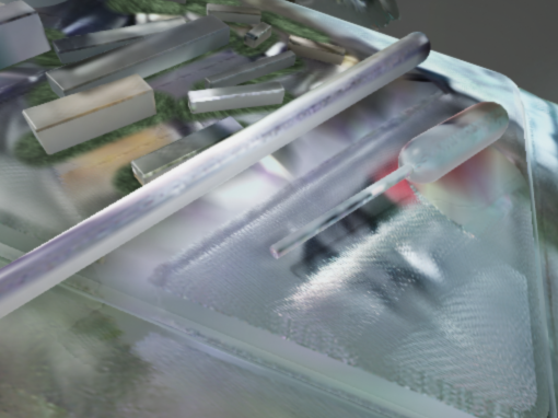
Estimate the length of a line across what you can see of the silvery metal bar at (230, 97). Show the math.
Real size ~ 5.7 cm
Edge pixels: (188, 102), (284, 91)
Size in pixels = sqrt((284 - 188)**2 + (102 - 91)**2) = 97 px
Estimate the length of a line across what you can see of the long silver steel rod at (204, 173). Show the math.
Real size ~ 1.7 cm
Edge pixels: (194, 156), (213, 189)
Size in pixels = sqrt((213 - 194)**2 + (189 - 156)**2) = 38 px
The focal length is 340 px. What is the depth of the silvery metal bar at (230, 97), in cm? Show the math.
Distance from the camera = focal length * real size / size in pixels = 340 * 5.7 / 97 = 20.0 cm
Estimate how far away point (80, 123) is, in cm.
16.0
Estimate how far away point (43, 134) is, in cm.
15.2
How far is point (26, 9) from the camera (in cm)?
18.3
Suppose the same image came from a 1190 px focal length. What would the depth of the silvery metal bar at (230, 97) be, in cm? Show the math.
Distance from the camera = focal length * real size / size in pixels = 1190 * 5.7 / 97 = 69.9 cm
